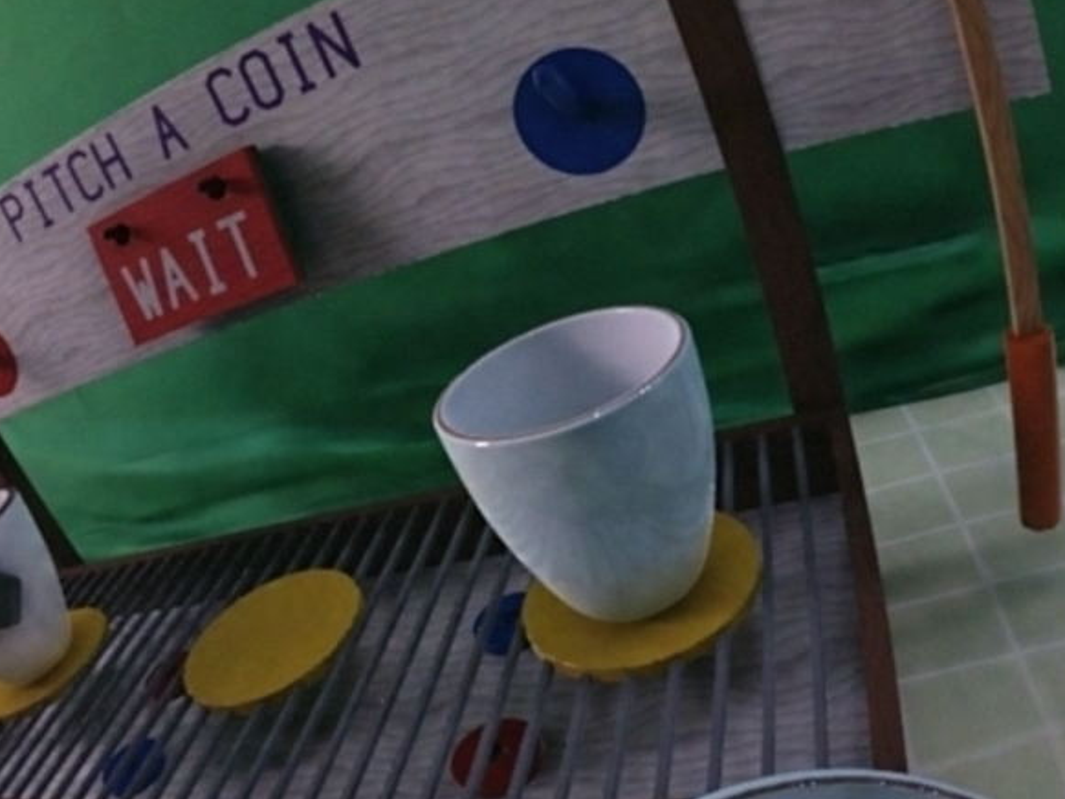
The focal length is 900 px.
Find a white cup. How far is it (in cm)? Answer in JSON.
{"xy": [572, 426], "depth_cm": 20.5}
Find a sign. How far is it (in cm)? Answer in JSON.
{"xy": [187, 251], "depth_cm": 32.5}
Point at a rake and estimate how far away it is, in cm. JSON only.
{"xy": [1034, 492], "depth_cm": 26.0}
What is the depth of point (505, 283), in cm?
45.6
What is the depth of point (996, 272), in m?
0.382
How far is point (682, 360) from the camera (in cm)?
21.3
